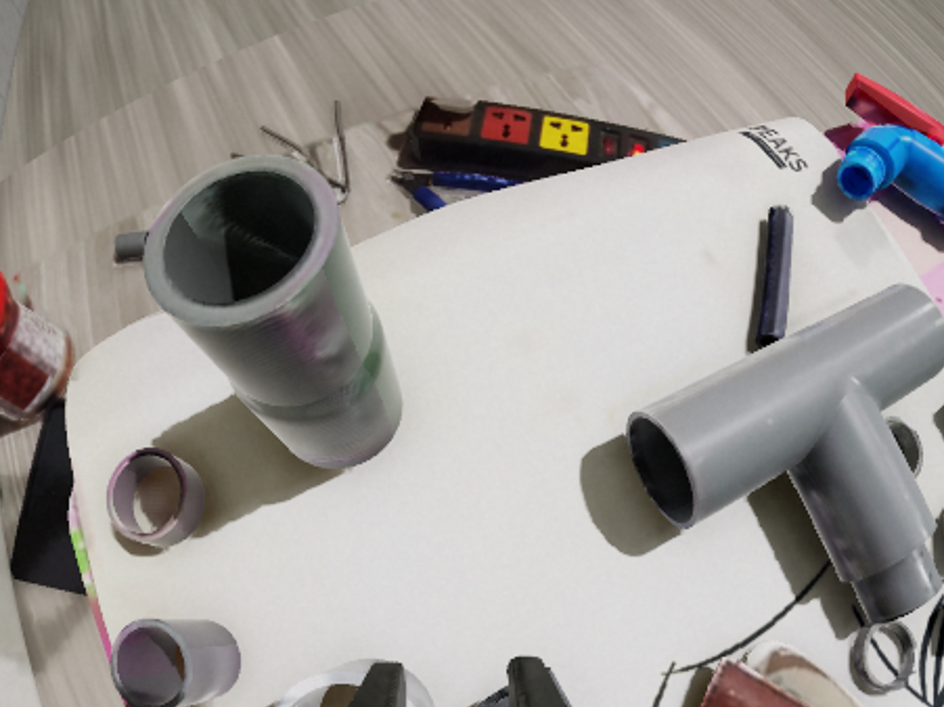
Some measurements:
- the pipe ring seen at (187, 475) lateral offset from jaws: Left by 75 millimetres
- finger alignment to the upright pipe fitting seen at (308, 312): Left by 23 millimetres and up by 51 millimetres
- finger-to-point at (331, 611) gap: 76 millimetres
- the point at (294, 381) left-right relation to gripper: Left
